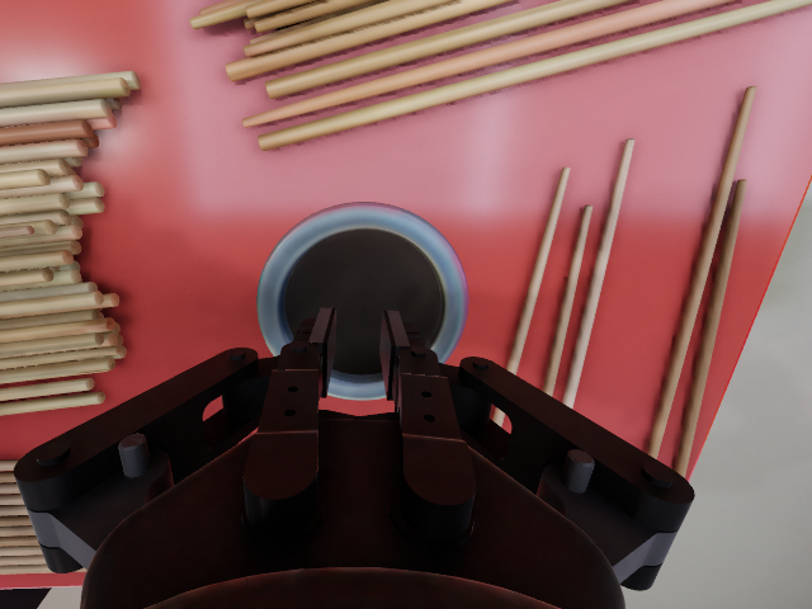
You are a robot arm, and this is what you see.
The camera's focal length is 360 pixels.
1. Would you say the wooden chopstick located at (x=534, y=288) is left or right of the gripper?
right
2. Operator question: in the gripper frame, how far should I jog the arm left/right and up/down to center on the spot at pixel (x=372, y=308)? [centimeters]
0.8 cm right / 1.3 cm down
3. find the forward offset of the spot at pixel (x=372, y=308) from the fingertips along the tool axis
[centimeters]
6.6 cm
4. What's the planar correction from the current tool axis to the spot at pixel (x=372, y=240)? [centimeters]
0.8 cm right / 2.9 cm up
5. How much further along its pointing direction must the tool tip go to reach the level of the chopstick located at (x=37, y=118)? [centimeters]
4.3 cm
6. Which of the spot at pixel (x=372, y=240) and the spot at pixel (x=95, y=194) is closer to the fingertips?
the spot at pixel (x=372, y=240)
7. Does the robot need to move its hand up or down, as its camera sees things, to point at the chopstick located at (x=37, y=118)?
up
